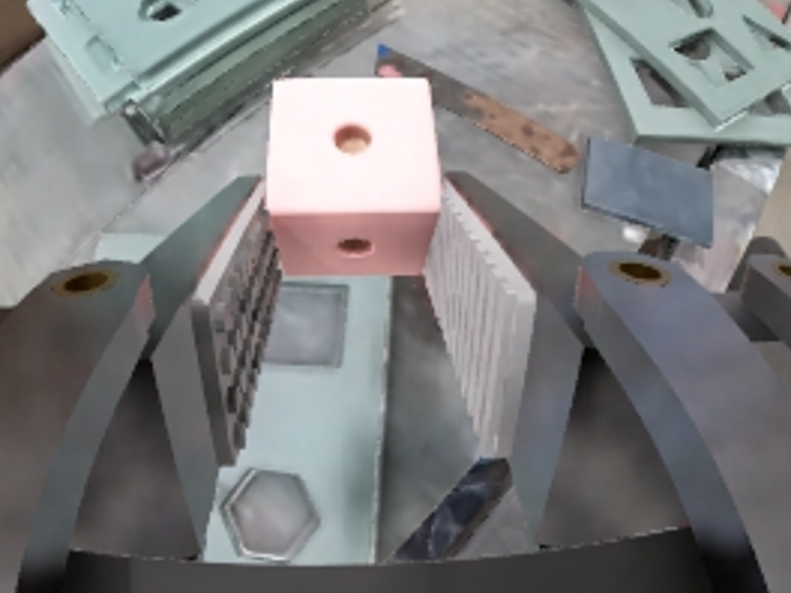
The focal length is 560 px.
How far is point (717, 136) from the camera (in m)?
0.21
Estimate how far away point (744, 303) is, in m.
0.05
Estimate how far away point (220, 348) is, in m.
0.06
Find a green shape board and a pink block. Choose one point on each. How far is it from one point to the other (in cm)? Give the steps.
Green shape board: pixel (738, 16), depth ≈ 22.9 cm
Pink block: pixel (376, 142), depth ≈ 9.3 cm
Gap in the image plane ≈ 25.0 cm
Depth gap = 22.9 - 9.3 = 13.6 cm
Straight-line distance = √(gap in the image plane² + depth gap²) = √(25.0² + 13.6²) = 28.5 cm
